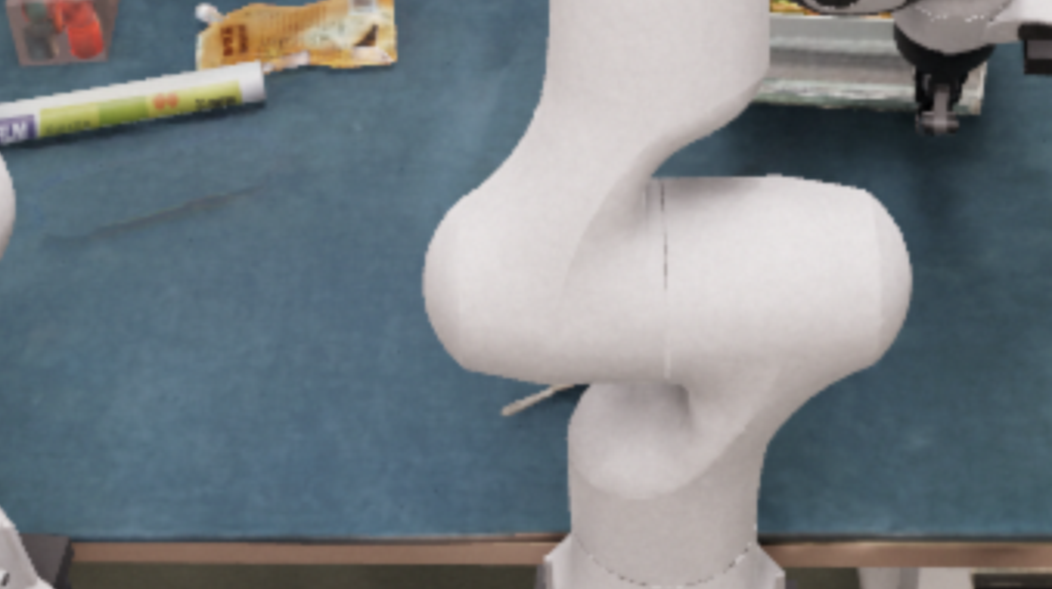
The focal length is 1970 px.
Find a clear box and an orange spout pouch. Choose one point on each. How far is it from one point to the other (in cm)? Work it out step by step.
Clear box: pixel (54, 4), depth ≈ 182.2 cm
Orange spout pouch: pixel (355, 35), depth ≈ 182.2 cm
Offset across the image ≈ 28.0 cm
Depth offset = 182.2 − 182.2 = 0.0 cm
Total distance = √(offset across the image² + depth offset²) = √(28.0² + 0.0²) = 28.0 cm
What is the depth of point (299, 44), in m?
1.826
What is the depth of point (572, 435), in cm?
113.9
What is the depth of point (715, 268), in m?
1.008
